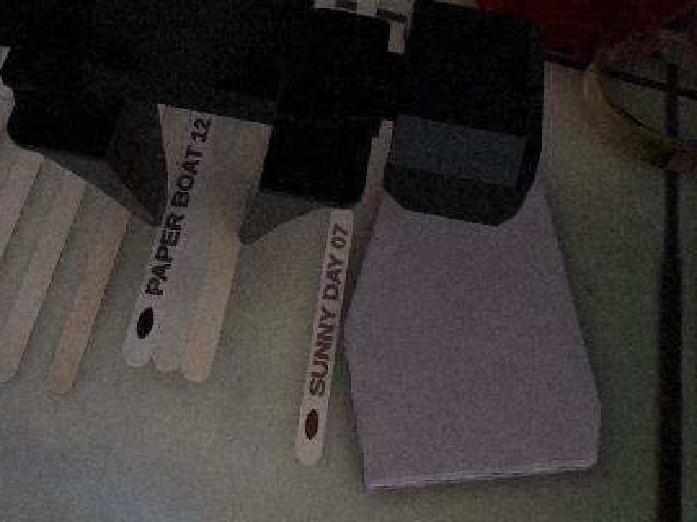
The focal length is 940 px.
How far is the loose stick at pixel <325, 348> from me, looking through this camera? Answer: approx. 35.6 cm
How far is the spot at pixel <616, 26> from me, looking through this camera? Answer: approx. 44.9 cm
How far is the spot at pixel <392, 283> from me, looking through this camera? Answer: approx. 36.6 cm
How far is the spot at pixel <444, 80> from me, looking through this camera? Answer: approx. 24.6 cm
